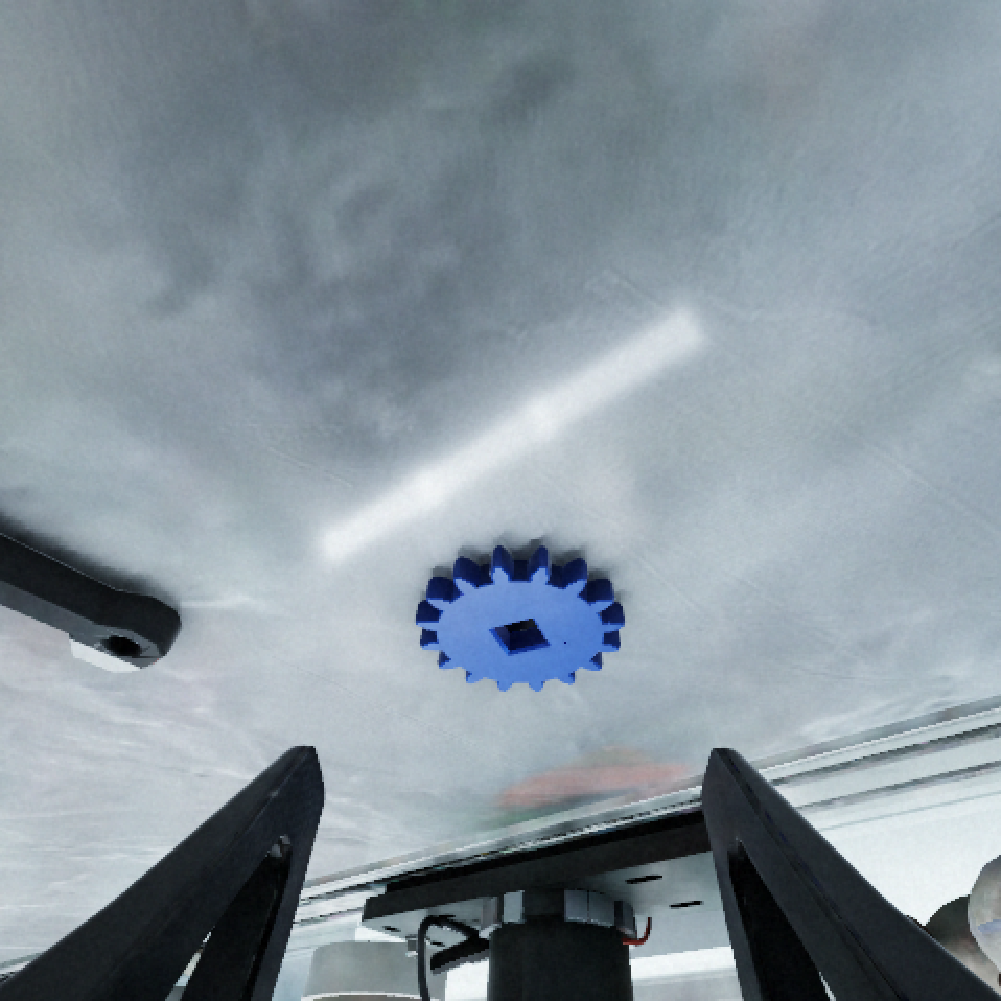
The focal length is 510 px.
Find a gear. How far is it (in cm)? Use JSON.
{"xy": [483, 648], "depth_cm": 13.0}
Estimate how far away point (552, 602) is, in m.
0.119
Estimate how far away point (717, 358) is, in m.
0.089
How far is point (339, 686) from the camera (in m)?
0.155
